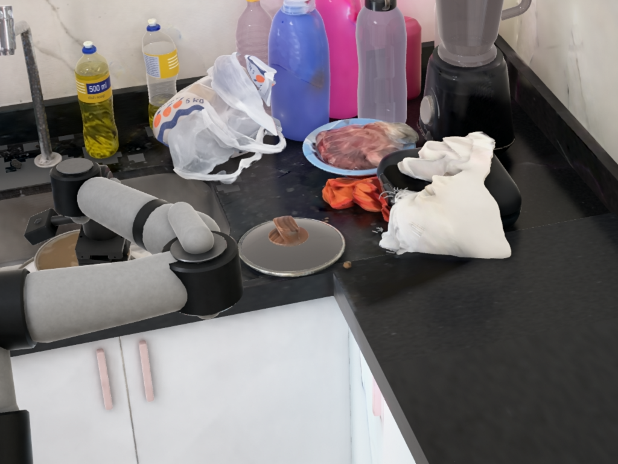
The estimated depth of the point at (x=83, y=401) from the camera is 7 feet.
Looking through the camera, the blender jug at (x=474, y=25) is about 8 feet away.
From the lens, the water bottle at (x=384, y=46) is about 8 feet away.
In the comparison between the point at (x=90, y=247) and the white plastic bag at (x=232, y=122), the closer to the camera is the point at (x=90, y=247).
